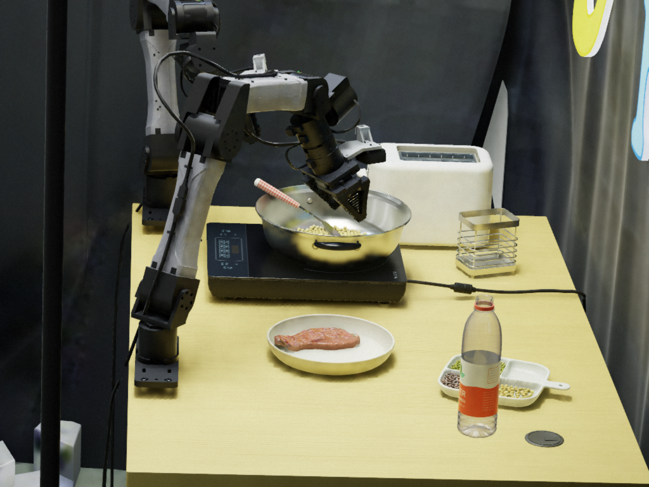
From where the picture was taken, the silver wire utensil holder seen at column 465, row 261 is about 4.75 m away.
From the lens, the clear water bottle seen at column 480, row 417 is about 4.02 m away.
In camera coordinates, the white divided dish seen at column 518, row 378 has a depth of 4.26 m.
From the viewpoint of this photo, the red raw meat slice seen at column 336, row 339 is 4.35 m away.
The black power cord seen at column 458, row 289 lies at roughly 4.59 m from the camera.
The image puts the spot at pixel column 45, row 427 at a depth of 3.47 m.
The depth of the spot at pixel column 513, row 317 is 4.53 m.
